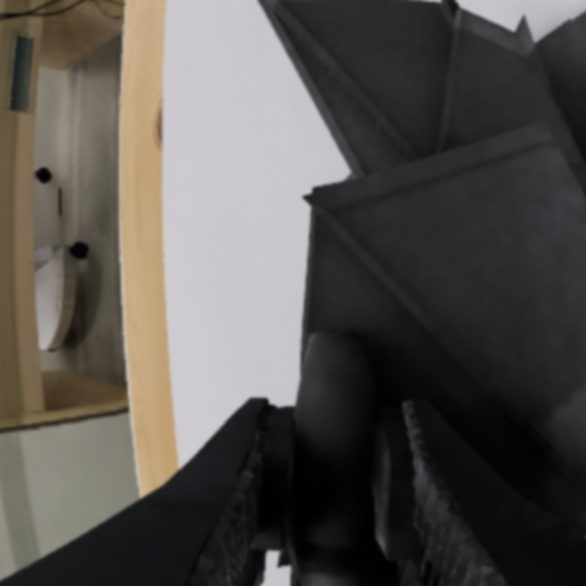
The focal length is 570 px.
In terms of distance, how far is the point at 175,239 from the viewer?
42.4 centimetres

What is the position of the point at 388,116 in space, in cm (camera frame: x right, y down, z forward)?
(2.4, -4.3, 13.6)

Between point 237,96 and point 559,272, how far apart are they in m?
0.31

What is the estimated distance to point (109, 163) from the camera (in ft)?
5.82

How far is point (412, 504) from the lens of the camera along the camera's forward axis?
0.08 meters

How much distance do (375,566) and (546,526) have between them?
4.8 centimetres

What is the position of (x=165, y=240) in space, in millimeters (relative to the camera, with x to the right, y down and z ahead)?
(-98, -38, 434)

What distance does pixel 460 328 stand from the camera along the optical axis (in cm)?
10.3

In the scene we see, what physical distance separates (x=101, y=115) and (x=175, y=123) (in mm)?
1574

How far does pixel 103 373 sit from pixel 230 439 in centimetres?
192.1

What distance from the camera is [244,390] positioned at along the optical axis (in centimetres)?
38.0

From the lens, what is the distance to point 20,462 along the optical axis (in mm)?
1355

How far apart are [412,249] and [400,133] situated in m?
0.04

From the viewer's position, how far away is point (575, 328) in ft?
0.33

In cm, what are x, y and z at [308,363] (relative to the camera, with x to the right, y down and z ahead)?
(0.2, 1.2, 9.7)

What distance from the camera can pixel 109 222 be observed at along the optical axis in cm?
178.3

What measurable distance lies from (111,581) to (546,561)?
39mm

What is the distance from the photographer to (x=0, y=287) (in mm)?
1356
